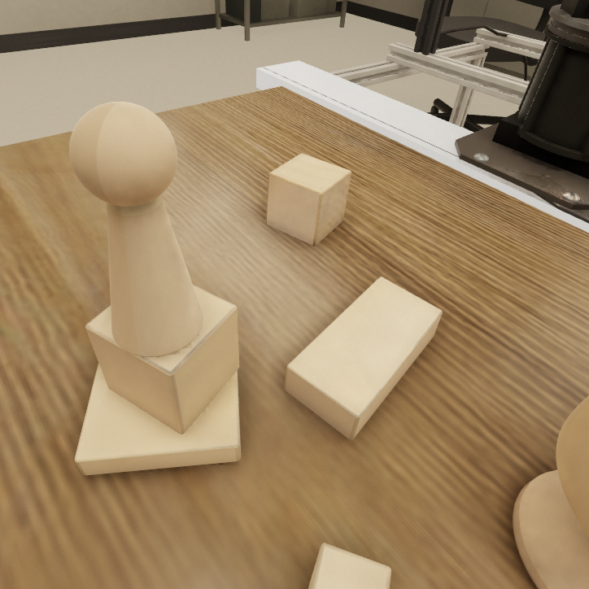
What distance separates the flat square wooden block at <112, 450> from the camera, in cm? Roughly is fine.
Answer: 13 centimetres
How much more remote from the camera is the spot at <525, 95> than the spot at <505, 462>, in cm? Roughly is fine.
Answer: 19 centimetres
does the wooden cube at <151, 381> sit further than 30 centimetres away from the lens
Reply YES or NO.
Answer: NO
Does the spot at <71, 185> appear deeper in the image than the spot at <311, 400>? Reply YES or NO.
Answer: YES
How far back from the lens is the spot at <45, 277>, in cm? Roughly is fine.
Answer: 18 centimetres
Find the distance between the spot at <391, 49> and the camera. (in cm) Roughly is fine.
Answer: 56 centimetres
Depth reading at the spot at <410, 396>, in cm? Roughly is fine.
Answer: 16 centimetres
Give the 3D distance separating the spot at <71, 185> and the spot at <391, 49>. (in cm) Roughly is fine.
Answer: 49 centimetres
